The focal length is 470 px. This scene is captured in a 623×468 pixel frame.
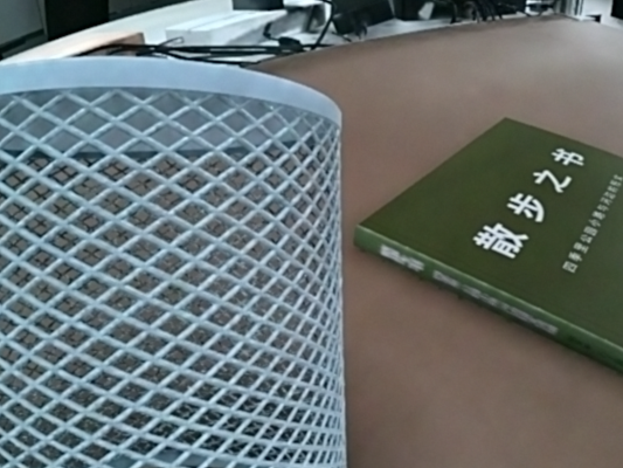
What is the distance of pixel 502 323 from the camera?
0.179 meters

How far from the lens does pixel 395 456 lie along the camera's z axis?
140mm

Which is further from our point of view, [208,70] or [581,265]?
[581,265]

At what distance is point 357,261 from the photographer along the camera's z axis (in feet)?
0.719

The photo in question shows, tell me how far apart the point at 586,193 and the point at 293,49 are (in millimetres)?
398

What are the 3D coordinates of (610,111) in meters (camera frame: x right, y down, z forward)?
(0.260, -0.112, 0.350)

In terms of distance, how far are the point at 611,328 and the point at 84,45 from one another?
632 millimetres

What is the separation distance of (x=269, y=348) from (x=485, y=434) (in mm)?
116

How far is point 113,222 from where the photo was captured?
4.7 centimetres

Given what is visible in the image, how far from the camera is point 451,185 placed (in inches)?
9.65

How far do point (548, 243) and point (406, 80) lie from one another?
265 millimetres

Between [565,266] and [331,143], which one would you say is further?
[565,266]

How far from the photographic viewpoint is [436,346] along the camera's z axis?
17.4 cm

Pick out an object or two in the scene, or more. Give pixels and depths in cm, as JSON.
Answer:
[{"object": "mesh pen holder", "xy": [174, 110], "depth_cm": 7.0}]

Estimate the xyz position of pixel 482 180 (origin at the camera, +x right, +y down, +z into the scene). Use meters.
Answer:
(0.093, -0.030, 0.247)

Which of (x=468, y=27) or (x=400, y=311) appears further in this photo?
(x=468, y=27)

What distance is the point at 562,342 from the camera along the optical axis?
6.44 inches

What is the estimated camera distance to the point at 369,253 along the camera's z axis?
223mm
